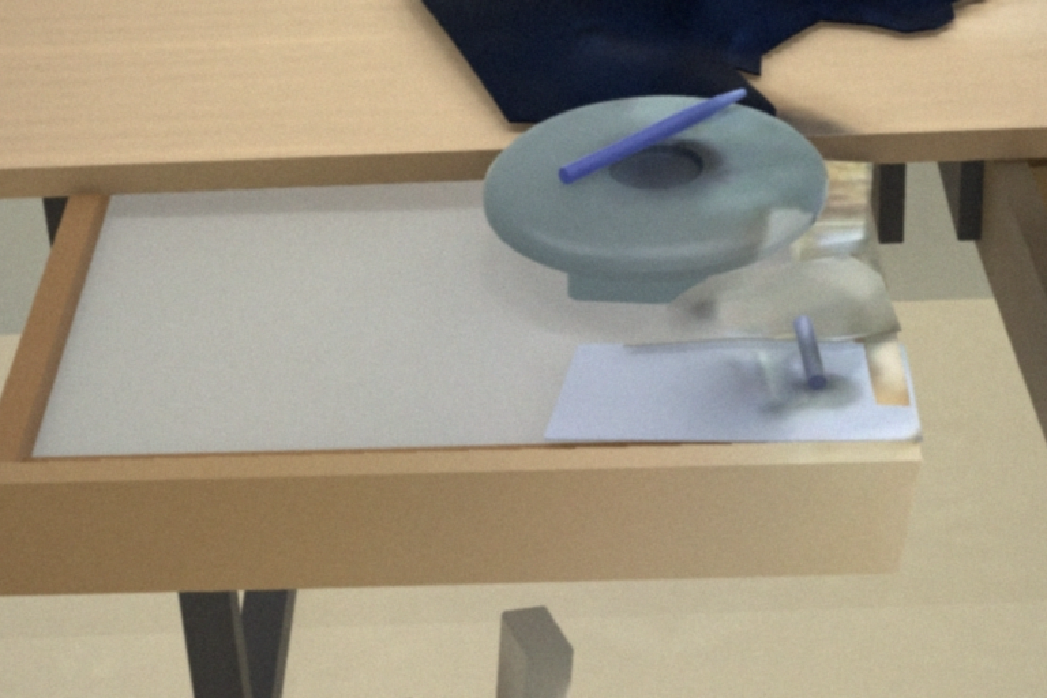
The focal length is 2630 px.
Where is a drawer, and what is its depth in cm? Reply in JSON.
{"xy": [325, 509], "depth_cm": 115.0}
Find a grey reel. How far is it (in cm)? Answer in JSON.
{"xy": [712, 187], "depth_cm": 128.4}
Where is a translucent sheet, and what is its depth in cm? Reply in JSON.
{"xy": [769, 308], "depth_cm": 124.3}
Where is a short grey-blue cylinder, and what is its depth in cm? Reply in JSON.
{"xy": [813, 364], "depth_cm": 119.0}
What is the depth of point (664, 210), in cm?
126.8
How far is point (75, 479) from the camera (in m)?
1.143
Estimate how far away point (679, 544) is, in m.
1.161
